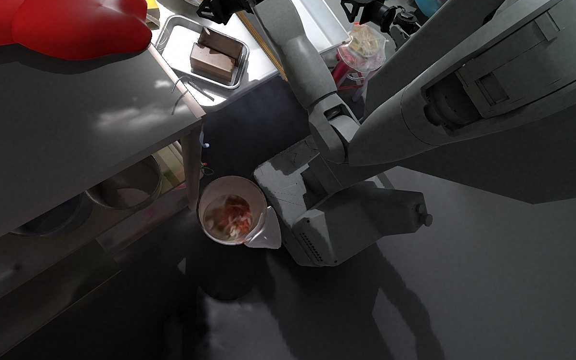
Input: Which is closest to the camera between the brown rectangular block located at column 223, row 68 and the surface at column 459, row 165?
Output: surface at column 459, row 165
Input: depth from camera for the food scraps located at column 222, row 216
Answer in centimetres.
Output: 112
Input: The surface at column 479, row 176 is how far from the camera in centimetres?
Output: 52
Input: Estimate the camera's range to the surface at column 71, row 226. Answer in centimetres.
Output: 62
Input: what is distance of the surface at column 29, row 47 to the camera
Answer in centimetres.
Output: 37
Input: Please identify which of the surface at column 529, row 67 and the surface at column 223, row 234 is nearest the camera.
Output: surface at column 529, row 67
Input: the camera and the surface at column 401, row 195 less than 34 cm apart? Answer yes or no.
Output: no
